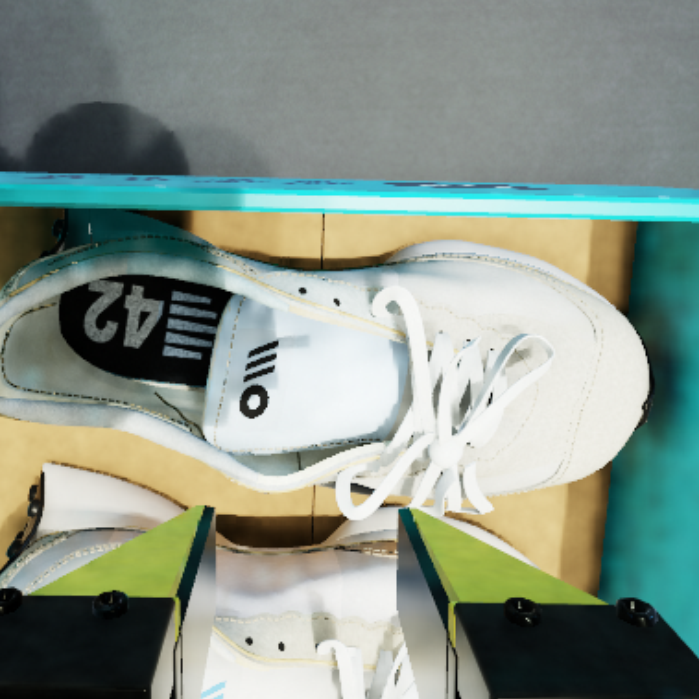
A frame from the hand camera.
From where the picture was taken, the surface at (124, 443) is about 14.0 inches away.
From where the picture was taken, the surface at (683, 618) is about 13.1 inches away.
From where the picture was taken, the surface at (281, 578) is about 12.5 inches away.
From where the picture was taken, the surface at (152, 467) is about 14.2 inches away.
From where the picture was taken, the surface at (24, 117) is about 12.2 inches away.
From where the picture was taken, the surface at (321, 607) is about 12.0 inches away.
